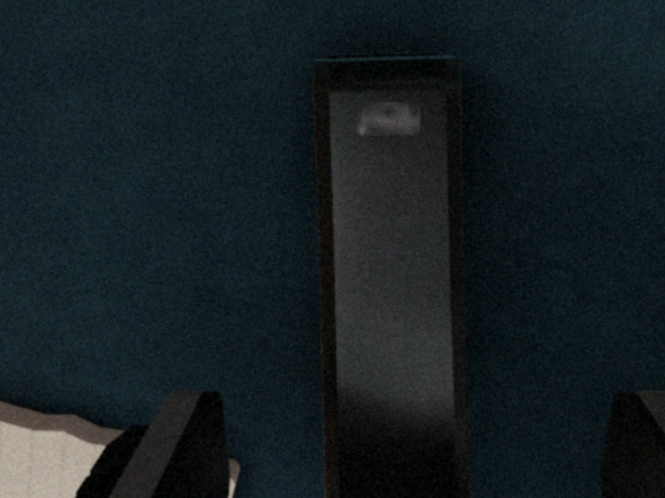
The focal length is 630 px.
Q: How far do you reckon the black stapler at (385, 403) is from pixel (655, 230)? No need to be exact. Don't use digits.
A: three inches
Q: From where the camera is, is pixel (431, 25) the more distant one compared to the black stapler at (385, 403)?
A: yep
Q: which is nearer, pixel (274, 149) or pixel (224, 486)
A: pixel (224, 486)
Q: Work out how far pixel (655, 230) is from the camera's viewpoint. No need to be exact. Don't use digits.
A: six inches
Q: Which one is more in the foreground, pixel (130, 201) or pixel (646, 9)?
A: pixel (646, 9)
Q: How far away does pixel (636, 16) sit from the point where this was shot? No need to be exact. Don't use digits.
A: five inches
